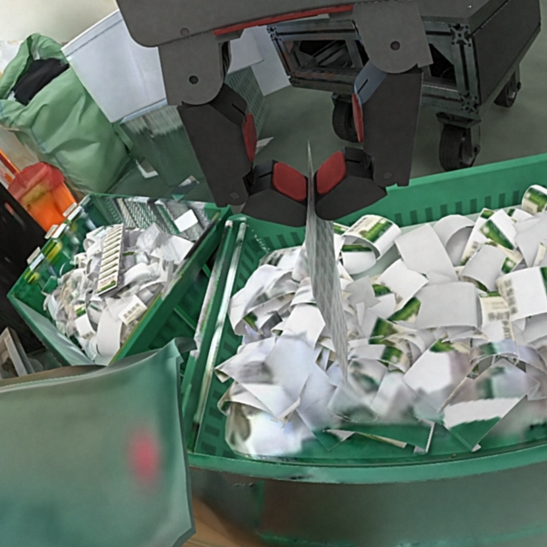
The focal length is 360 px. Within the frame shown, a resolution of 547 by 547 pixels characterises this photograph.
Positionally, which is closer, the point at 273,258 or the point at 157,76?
the point at 273,258

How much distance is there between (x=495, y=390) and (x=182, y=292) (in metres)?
0.465

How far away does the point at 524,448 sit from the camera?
0.399m

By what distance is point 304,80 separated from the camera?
79.0 cm

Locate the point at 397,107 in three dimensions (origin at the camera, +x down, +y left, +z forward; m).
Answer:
(-0.100, -0.078, 0.196)

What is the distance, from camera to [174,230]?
0.789m

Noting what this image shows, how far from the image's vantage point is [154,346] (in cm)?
56.5

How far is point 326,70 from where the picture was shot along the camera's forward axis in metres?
0.724

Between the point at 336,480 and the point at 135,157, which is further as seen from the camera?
the point at 135,157

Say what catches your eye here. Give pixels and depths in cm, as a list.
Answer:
- sticker sheet (320, 273): 27.0 cm

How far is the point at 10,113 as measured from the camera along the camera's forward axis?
1127 mm

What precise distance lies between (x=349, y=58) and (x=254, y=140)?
764mm

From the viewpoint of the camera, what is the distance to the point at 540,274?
32.1 centimetres

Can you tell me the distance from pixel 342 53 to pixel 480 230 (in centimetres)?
70.6

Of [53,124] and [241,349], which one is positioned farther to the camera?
[53,124]

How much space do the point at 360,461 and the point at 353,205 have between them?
0.906 ft

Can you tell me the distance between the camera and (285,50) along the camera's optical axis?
74.2 centimetres

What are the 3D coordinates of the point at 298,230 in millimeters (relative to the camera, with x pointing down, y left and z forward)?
(-68, -39, 569)
